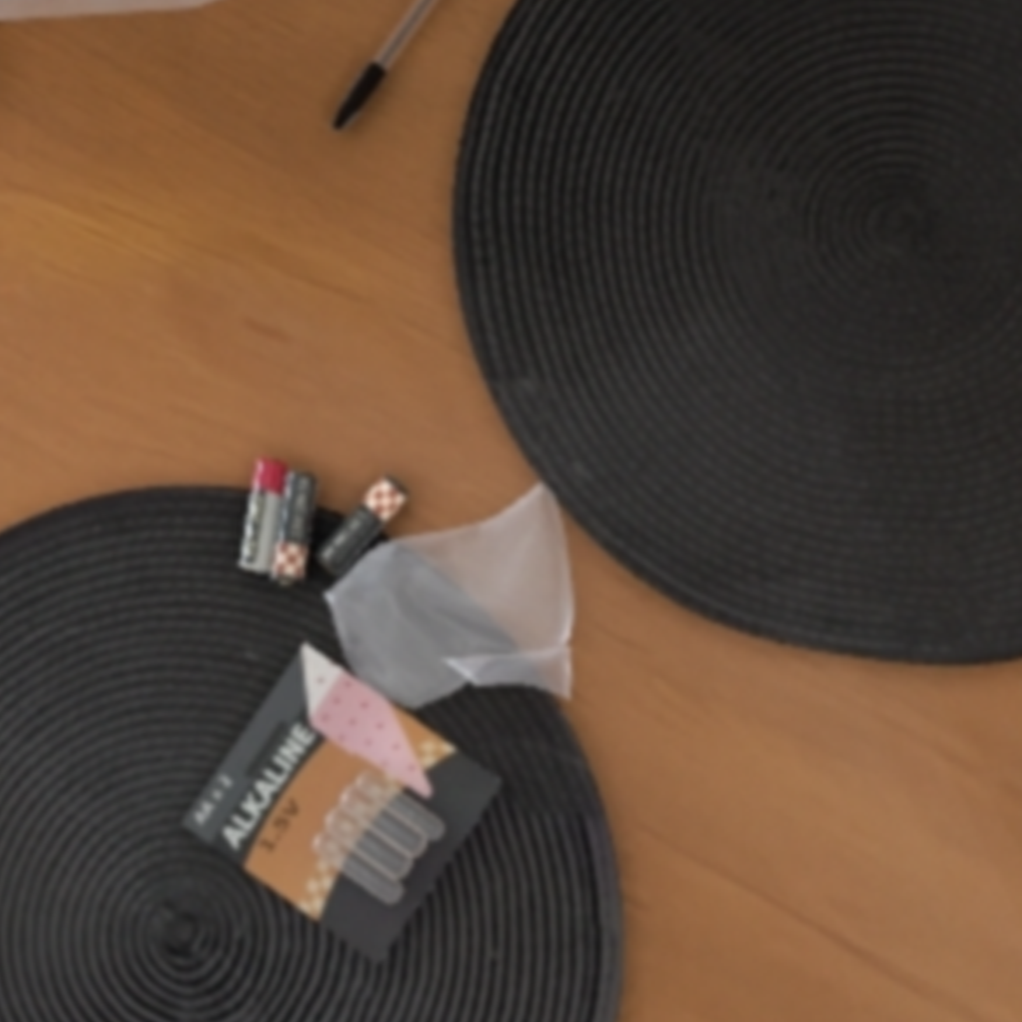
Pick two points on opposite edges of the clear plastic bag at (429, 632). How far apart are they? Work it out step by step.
Real size ~ 10.5 cm
Opposite edges: (346, 660), (569, 586)
Size in the image = sqrt((569 - 346)**2 + (660 - 586)**2) = 235 px
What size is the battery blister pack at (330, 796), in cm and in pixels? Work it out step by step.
Real size ~ 10.7 cm
Opposite edges: (241, 734), (440, 873)
Size in the image = sqrt((440 - 241)**2 + (873 - 734)**2) = 243 px
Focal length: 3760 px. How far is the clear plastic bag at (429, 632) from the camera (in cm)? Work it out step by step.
Distance from the camera = focal length * real size / size in the image = 3760 * 10.5 / 235 = 168.0 cm
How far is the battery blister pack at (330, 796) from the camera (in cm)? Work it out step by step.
Distance from the camera = focal length * real size / size in the image = 3760 * 10.7 / 243 = 165.6 cm
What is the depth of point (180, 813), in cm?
168.7
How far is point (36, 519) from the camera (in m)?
1.720
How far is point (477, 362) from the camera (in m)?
1.696
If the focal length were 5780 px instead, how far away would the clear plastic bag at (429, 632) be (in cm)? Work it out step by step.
Distance from the camera = focal length * real size / size in the image = 5780 * 10.5 / 235 = 258.3 cm
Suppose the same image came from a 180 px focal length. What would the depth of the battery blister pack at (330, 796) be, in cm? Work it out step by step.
Distance from the camera = focal length * real size / size in the image = 180 * 10.7 / 243 = 7.9 cm
